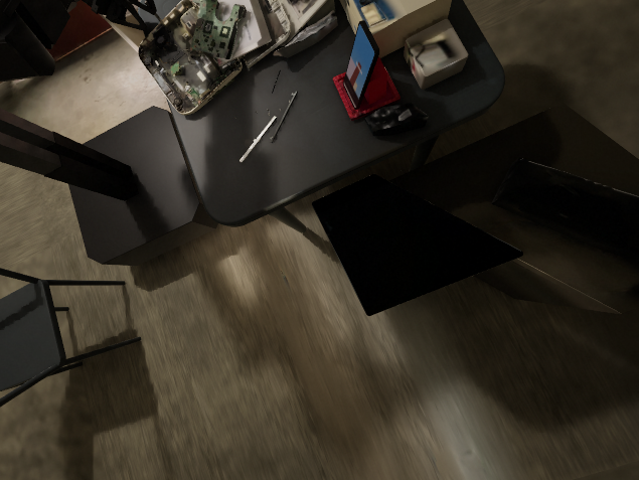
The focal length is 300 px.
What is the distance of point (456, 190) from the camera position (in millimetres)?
833

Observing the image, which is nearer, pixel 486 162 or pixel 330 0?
pixel 330 0

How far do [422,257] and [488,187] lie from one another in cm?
29.9

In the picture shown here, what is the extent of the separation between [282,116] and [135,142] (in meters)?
1.019

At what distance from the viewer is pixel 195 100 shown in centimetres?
79.2

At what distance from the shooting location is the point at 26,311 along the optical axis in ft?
3.894

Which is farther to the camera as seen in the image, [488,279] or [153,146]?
[153,146]

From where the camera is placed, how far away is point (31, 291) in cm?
119.3

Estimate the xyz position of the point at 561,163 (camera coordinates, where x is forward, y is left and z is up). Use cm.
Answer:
(79.8, -62.4, 19.9)

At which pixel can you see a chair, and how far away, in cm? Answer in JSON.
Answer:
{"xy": [26, 346], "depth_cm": 116.8}

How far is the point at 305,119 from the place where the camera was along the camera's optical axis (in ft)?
2.441

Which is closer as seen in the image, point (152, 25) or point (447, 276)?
point (447, 276)

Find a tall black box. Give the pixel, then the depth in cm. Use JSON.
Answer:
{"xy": [381, 218], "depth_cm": 73.8}

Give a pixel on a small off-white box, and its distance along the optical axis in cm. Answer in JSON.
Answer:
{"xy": [428, 54], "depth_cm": 66.4}

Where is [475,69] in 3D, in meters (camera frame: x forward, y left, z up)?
(0.689, -0.348, 0.381)

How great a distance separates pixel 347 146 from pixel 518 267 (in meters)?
0.580

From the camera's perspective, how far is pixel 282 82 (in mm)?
767

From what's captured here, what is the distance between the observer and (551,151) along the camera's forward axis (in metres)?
0.805

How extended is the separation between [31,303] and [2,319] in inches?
6.30

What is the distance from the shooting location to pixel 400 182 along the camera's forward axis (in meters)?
0.862
